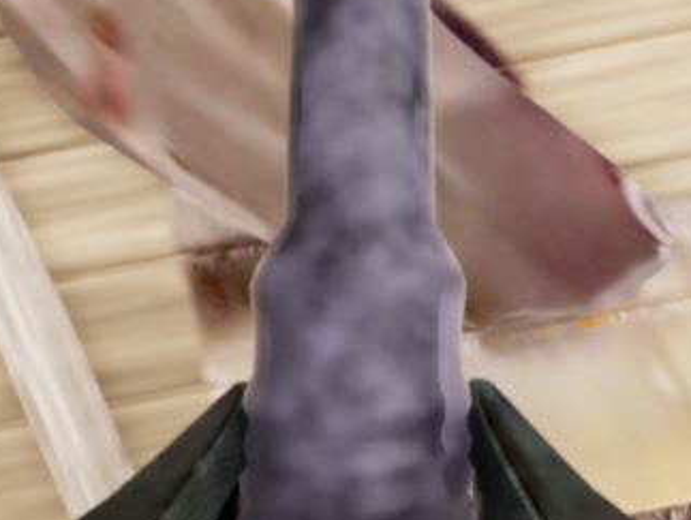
- What's the z-distance of point x=369, y=285 from the camera?
- 7.5 centimetres
- Length of the straight line joining the long wooden stick at pixel x=65, y=446 and point x=287, y=221?
- 12.4 centimetres
- What's the distance from my viewpoint to the long wooden stick at pixel x=65, y=446?
- 16.9 centimetres
- depth check: point x=101, y=88 beyond point x=289, y=174?
- yes
- Need the farther of point x=187, y=193 and point x=443, y=292 from the camera.
- point x=187, y=193
- Distance between point x=289, y=174 and point x=443, y=292 please
- 3.3 centimetres
- How much distance separates the camera from point x=360, y=416?
- 7.3 centimetres
